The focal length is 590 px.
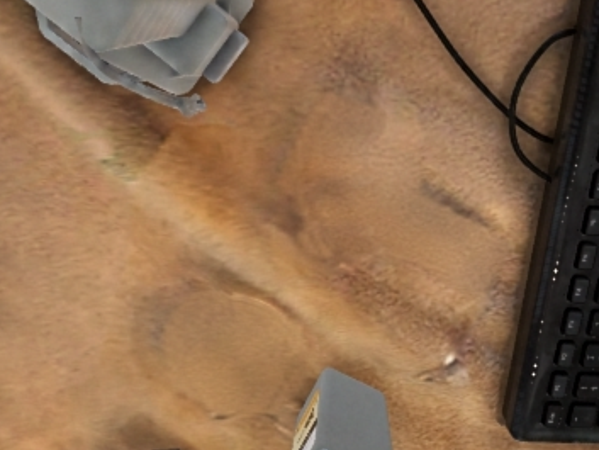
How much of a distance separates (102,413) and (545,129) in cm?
30.6

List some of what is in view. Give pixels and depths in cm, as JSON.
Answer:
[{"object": "jar", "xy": [343, 427], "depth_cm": 29.3}]

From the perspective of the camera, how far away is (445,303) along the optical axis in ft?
1.10

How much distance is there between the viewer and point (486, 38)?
293mm

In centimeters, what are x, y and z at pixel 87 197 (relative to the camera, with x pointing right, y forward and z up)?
(-11.5, 33.1, 1.5)

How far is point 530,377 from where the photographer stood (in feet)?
1.04

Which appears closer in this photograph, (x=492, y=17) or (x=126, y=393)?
(x=492, y=17)

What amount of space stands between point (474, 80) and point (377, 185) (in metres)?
0.07

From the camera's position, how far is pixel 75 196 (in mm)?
331

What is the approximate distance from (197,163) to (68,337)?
13.2cm

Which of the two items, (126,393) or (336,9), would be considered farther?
(126,393)

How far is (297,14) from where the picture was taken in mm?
297

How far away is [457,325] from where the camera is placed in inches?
13.22

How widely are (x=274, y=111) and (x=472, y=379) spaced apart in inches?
7.42

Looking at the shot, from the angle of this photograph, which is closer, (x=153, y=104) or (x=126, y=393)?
(x=153, y=104)

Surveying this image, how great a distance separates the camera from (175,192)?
32.0 cm

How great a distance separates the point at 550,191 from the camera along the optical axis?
0.30m

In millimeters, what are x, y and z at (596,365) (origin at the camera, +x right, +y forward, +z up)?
(164, 313, -78)
